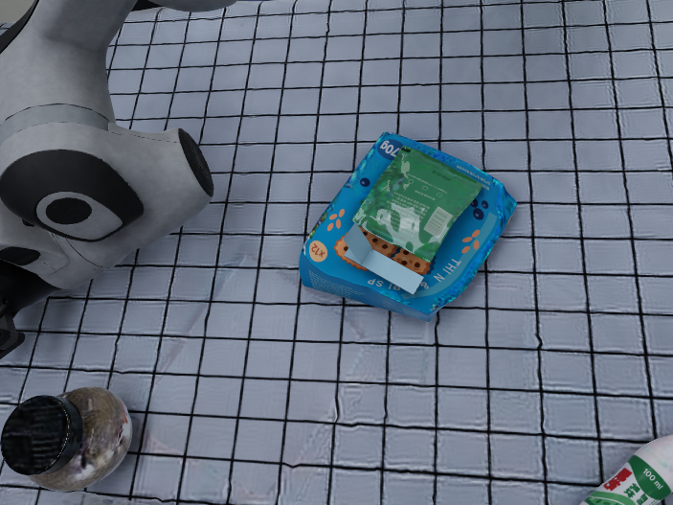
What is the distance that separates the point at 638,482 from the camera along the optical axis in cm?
48.0

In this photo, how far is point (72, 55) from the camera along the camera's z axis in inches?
19.35

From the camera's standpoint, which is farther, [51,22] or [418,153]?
[418,153]

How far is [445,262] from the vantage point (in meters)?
0.575

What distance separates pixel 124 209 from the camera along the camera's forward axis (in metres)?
0.491

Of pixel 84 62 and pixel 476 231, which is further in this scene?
pixel 476 231

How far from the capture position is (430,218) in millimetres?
559

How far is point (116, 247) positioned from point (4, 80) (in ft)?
0.543

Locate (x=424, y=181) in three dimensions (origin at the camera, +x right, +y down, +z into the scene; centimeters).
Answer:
(8.6, -6.9, 57.5)

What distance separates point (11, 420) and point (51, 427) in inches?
1.50

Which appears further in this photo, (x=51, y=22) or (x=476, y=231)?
(x=476, y=231)

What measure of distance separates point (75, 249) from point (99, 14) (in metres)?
0.205

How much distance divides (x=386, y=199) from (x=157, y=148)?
0.215 meters

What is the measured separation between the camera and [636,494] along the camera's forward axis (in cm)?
47.7

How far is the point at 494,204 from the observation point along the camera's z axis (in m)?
0.579

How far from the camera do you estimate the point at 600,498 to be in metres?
0.484

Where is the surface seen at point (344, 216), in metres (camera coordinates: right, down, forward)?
(0.008, -0.037, 0.590)

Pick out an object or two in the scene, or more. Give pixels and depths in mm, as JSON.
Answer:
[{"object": "food package", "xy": [422, 200], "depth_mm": 565}, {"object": "white bottle", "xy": [633, 486], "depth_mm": 480}, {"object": "jar", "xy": [89, 459], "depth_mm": 528}]
